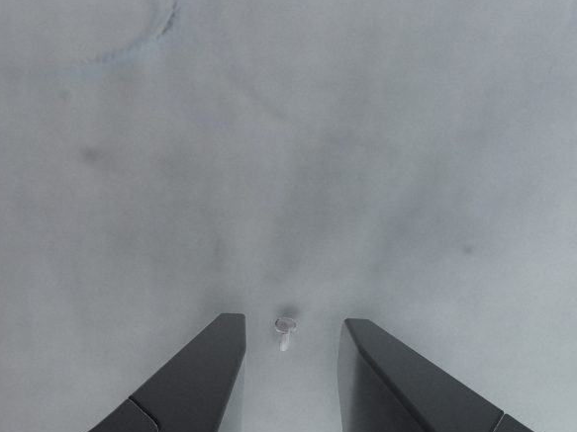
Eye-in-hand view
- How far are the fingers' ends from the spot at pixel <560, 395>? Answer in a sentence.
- Measured at the fingertips, my distance to the spot at pixel <560, 395> is 2.1 inches.
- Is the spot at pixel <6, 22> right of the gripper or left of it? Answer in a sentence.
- Compared with the jaws, the spot at pixel <6, 22> is off to the left.
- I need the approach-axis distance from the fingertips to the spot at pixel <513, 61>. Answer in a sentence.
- In the gripper's forward direction, the gap from the tips to the spot at pixel <513, 61> measures 0.3 inches.
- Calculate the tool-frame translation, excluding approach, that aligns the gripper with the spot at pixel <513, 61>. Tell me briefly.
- It's 1.3 inches to the right and 1.7 inches up.
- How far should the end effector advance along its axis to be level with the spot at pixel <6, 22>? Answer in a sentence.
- Projected onto the approach axis, the distance from the fingertips to the spot at pixel <6, 22> comes to 0.3 inches.
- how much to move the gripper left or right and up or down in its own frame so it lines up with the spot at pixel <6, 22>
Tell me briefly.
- It's 1.6 inches to the left and 2.0 inches up.
